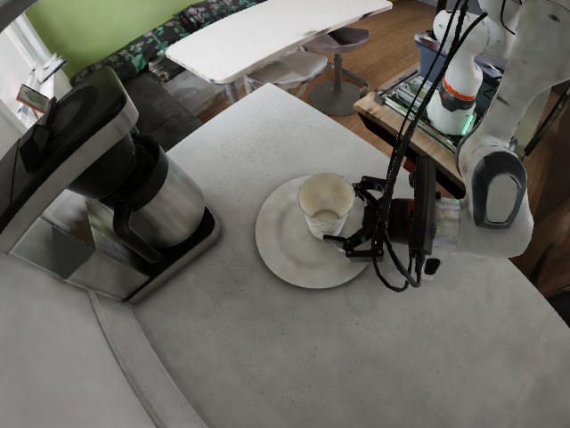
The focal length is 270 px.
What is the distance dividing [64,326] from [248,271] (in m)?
0.33

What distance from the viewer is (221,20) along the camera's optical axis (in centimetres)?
143.5

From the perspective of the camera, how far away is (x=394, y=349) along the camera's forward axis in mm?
384

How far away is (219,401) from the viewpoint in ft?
1.24

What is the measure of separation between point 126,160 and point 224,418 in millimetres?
439

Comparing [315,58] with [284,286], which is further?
[315,58]

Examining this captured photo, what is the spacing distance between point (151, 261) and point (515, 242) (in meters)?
0.57

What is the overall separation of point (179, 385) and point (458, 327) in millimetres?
513

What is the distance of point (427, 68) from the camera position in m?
0.81

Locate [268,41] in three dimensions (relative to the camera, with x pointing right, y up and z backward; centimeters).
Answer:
(-8.5, 88.7, -118.6)

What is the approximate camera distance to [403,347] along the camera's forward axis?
15.10 inches

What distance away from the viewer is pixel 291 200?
52.7 centimetres

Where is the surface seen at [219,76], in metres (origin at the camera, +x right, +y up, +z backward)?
(-0.294, 0.619, -1.075)

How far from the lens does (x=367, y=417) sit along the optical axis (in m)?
0.34

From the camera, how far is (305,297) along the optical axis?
448 mm

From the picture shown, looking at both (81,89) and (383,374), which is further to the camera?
(383,374)

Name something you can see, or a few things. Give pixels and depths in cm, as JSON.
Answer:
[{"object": "white speckled paper cup", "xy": [334, 200], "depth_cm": 47.5}, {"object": "steel coffee carafe", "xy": [151, 189], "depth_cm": 35.5}]

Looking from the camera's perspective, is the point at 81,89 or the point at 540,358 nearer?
the point at 81,89
